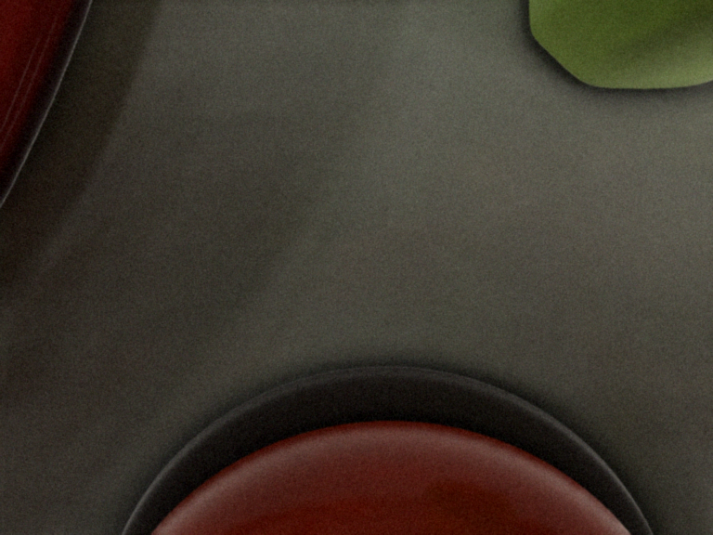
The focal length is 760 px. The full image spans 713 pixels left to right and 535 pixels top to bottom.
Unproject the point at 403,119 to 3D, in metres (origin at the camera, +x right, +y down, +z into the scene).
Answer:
(0.006, -0.018, 0.091)

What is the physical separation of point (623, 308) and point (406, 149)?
33 mm

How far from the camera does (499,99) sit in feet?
0.30

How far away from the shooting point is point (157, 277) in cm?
9.2

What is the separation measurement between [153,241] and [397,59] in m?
0.04

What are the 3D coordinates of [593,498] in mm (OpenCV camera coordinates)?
(24, 24, 77)

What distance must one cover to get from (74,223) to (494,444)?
56mm

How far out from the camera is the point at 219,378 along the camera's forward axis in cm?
9.3

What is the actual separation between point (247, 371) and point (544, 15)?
0.175 feet

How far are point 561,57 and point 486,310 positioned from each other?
0.03 m

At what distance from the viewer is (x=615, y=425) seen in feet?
0.31

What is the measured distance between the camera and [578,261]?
0.09 meters

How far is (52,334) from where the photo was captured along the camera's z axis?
9.3 centimetres

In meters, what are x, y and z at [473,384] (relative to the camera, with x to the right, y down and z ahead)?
(0.014, 0.014, 0.089)

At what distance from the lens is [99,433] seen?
3.69 inches

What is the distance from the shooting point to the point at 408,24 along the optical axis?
9.0 cm

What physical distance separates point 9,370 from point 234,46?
4.8cm

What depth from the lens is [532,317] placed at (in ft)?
0.30
